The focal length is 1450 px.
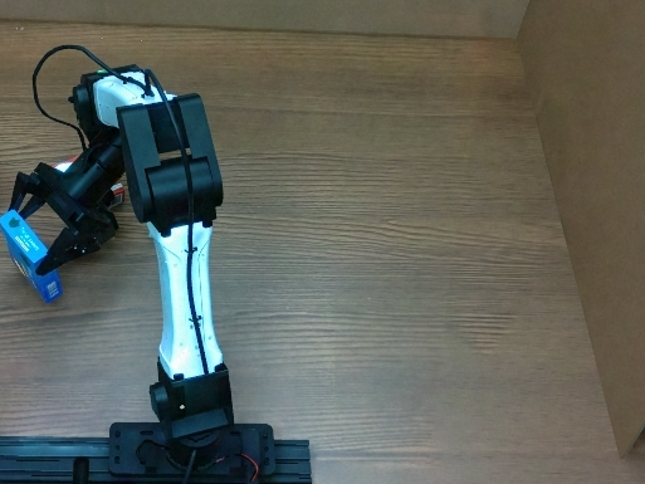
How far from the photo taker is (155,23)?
2250 mm

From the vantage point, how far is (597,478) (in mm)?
1863

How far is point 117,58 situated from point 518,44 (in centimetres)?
64.0

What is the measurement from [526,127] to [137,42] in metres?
0.609

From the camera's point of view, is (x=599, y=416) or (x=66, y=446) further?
(x=599, y=416)

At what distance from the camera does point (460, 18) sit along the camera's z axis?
2.295 m

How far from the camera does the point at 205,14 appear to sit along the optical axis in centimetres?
224.5

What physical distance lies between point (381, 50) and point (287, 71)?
16.1 cm

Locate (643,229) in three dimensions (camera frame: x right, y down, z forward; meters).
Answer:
(0.397, -0.016, 1.820)

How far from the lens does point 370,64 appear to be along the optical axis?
2258mm

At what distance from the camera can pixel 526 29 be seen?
2.290m

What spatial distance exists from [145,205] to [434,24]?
2.995 ft

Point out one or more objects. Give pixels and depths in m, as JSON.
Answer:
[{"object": "blue box", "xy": [18, 231], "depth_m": 1.802}]

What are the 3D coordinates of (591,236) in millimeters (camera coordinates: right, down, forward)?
(366, -7, 1994)

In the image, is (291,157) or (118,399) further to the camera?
(291,157)

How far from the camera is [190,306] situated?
159.9cm

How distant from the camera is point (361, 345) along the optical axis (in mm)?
1936

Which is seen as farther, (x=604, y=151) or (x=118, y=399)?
(x=604, y=151)
